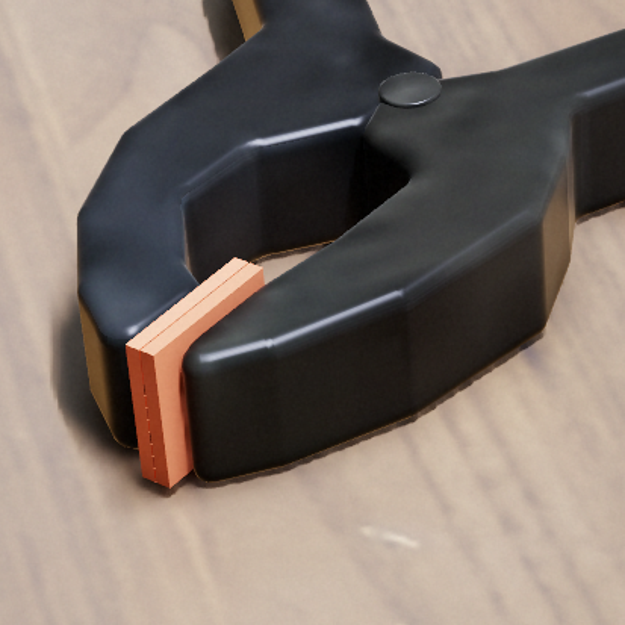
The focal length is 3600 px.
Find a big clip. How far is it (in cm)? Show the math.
Pixel: (247, 388)
Opposite edges: (77, 244), (572, 244)
Span in pixels = 572 - 77 = 495 px
Real span ≈ 7.6 cm
Distance = focal length · real span / span in pixels = 3600 · 7.6 / 495 = 55.3 cm
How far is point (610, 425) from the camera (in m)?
0.527
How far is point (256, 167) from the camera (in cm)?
56.0
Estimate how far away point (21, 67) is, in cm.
62.8
